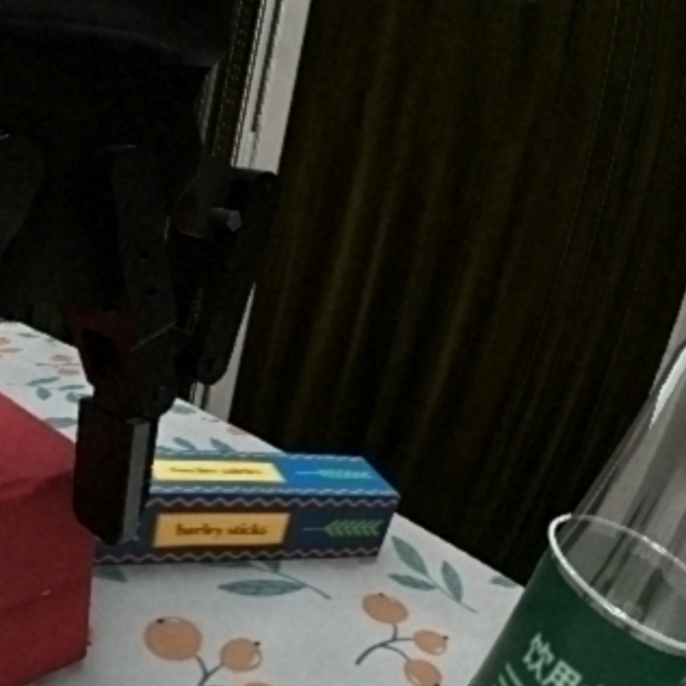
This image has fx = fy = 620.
What's the depth of point <278, 414> in this frame, in mm?
=> about 638 millimeters
Depth estimate for point <301, 518>, please. Use mm.
=> about 328 millimeters
Distance from point <191, 345> to point <615, 265>, in mm?
=> about 683 millimeters
What distance is point <615, 265> from the camera at, in mm?
=> about 722 millimeters
